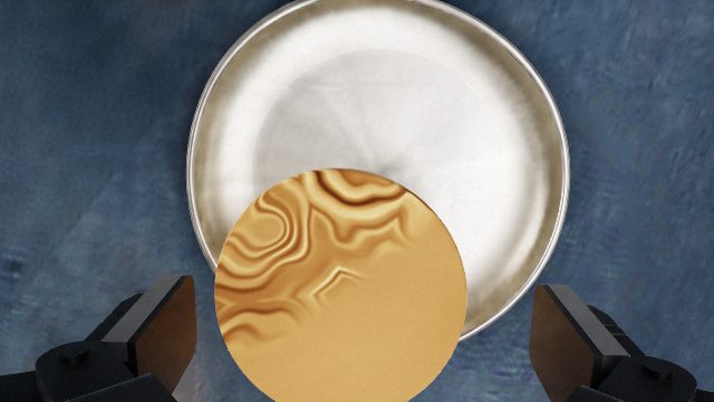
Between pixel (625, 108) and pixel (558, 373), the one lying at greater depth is pixel (625, 108).
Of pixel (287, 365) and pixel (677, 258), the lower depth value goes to pixel (287, 365).
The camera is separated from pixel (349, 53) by 20.5 cm.
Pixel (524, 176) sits 21.4 cm from the camera.
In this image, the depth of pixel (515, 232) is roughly 21.9 cm.
